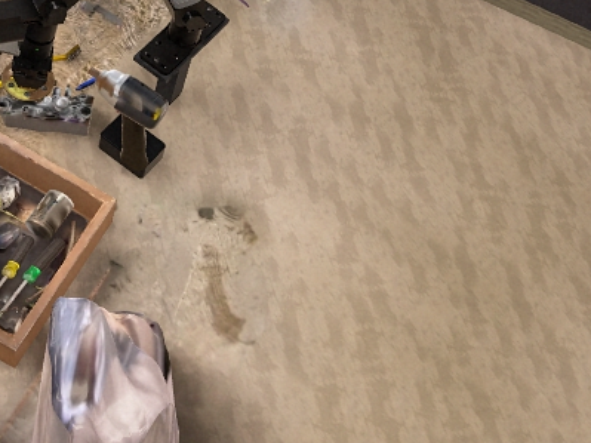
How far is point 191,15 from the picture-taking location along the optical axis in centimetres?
181.1

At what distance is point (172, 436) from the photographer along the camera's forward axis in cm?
168.0

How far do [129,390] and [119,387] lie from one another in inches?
0.71

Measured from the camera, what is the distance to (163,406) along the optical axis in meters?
1.641

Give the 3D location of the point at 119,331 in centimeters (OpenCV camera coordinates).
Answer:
(-29.8, 18.5, 166.0)

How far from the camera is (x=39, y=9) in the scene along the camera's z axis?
5.272 ft

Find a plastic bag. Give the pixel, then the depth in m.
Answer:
[86,396], 1.586 m

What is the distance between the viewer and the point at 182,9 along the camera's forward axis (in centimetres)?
179.9

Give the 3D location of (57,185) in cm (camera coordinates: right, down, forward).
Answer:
(-45.7, -6.7, 188.4)

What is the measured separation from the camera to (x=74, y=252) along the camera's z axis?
1.789 metres

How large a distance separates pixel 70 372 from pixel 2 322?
0.244 m

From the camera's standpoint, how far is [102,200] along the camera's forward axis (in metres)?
1.848

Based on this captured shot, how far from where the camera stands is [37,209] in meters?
1.829
